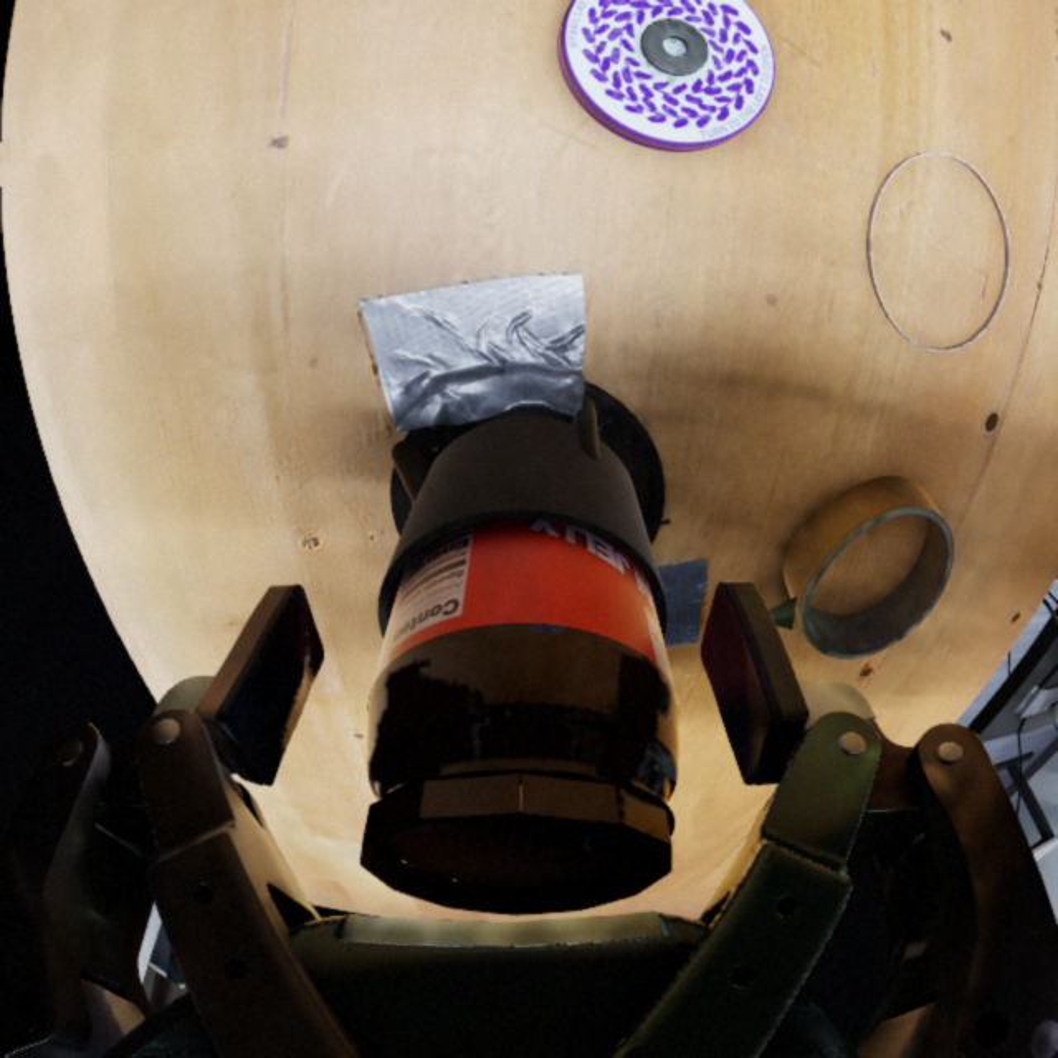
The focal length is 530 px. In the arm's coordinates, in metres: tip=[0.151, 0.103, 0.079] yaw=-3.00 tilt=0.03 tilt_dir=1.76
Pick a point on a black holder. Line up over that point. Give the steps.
Black holder: at (480, 450)
Spot straight below the gripper: (517, 447)
Gap right in the image ≈ -0.011 m
Gap up in the image ≈ 0.011 m
Image right, in the arm's axes = (cos(yaw), sin(yaw)) = (cos(-3.00), sin(-3.00)) = (-0.990, -0.141)
Image up, in the arm's axes = (-sin(yaw), cos(yaw)) = (0.141, -0.990)
Move = gap right * image right + gap up * image up = -0.011 * (-0.990, -0.141) + 0.011 * (0.141, -0.990) = (0.012, -0.009) m
New position = tip + move = (0.151, 0.103) + (0.012, -0.009) = (0.163, 0.094) m
Length of the move = sqrt(0.012^2 + (-0.009)^2) = 0.015 m
Lined up already (within 0.02 m)? 0.015 < 0.02, so yes
